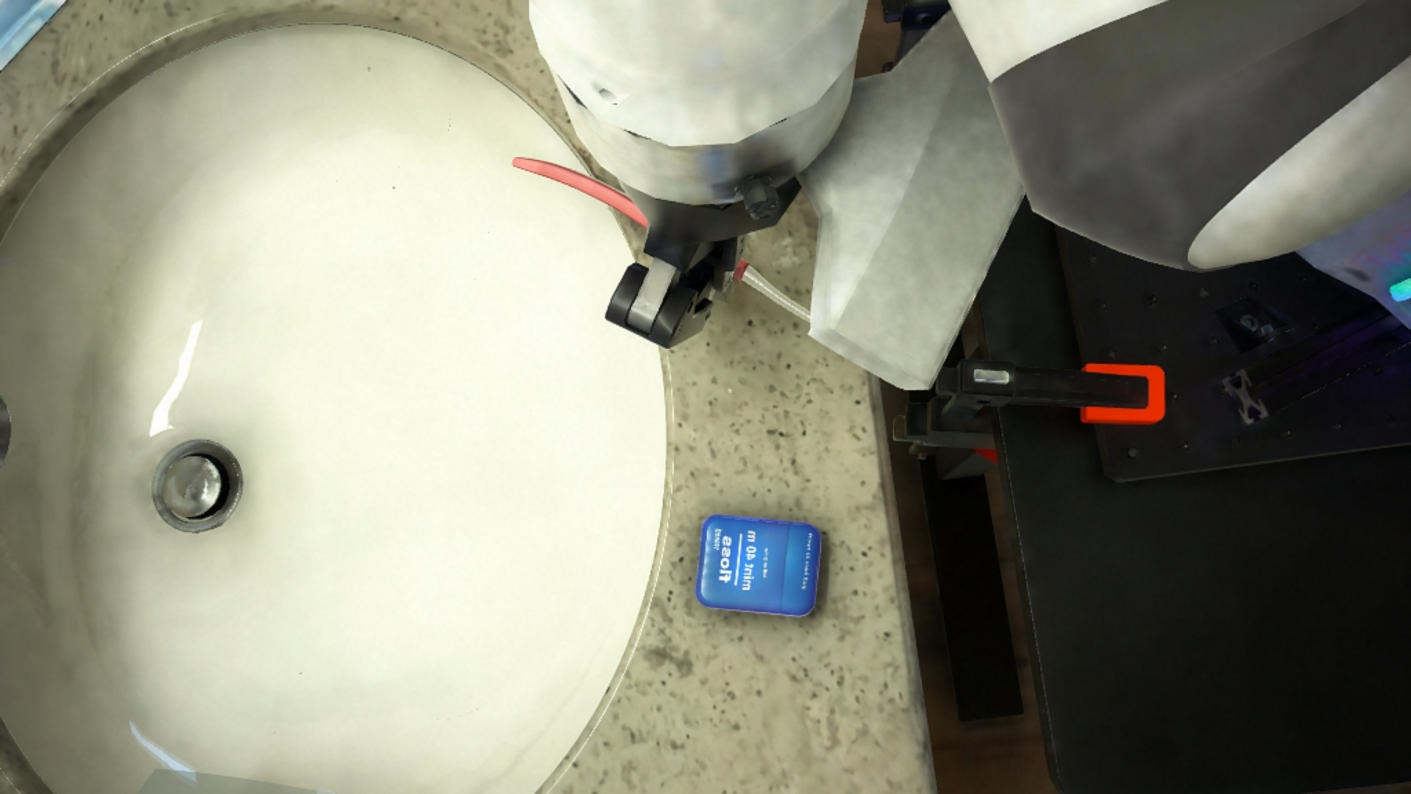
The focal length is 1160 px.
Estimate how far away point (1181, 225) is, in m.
0.220
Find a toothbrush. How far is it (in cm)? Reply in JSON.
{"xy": [593, 186], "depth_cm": 53.8}
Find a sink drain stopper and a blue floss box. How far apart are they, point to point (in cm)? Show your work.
Sink drain stopper: pixel (197, 485), depth ≈ 67.5 cm
Blue floss box: pixel (747, 574), depth ≈ 49.8 cm
Offset across the image ≈ 31.4 cm
Depth offset = 67.5 - 49.8 = 17.7 cm
Straight-line distance = sqrt(offset across the image^2 + depth offset^2) = sqrt(31.4^2 + 17.7^2) = 36.0 cm
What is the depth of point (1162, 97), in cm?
20.0
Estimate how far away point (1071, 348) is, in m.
0.600
